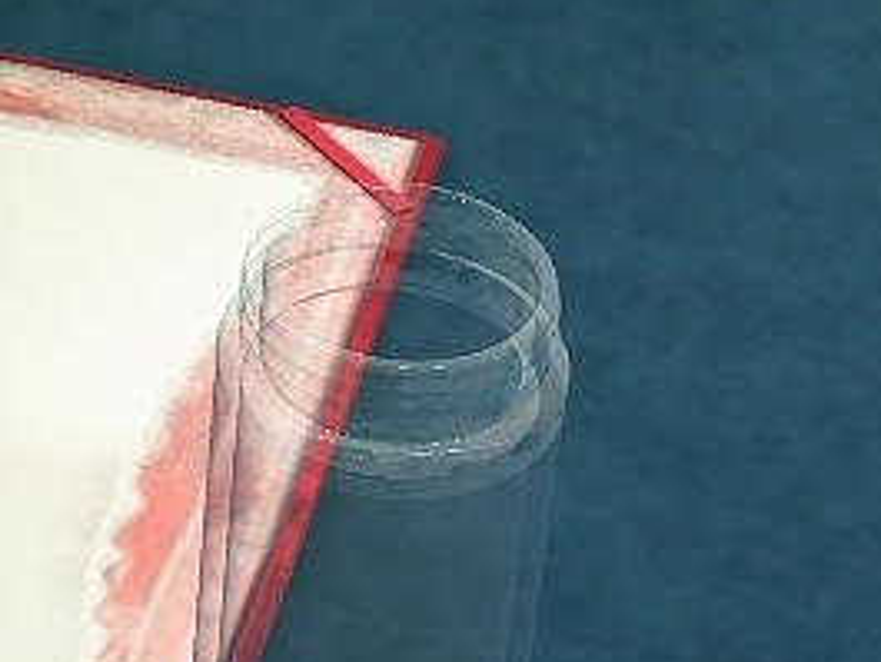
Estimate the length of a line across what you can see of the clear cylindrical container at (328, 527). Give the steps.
Real size ≈ 6.6 cm
Edges: (203, 518), (544, 544)
Size in the image = √((544 - 203)² + (544 - 518)²) = 342 px
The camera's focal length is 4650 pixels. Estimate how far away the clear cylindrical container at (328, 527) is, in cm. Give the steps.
Distance = focal length · real size / size in the image = 4650 · 6.6 / 342 = 89.7 cm
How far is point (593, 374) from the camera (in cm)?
116.6
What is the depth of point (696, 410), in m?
1.16
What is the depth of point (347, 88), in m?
1.25
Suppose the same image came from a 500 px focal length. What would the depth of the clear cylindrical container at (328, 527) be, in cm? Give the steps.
Distance = focal length · real size / size in the image = 500 · 6.6 / 342 = 9.6 cm
